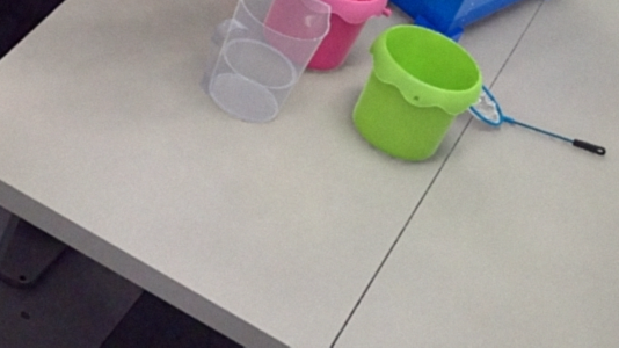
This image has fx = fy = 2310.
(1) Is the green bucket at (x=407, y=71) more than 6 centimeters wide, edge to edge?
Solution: Yes.
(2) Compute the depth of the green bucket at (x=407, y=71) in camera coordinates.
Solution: 236 centimeters.
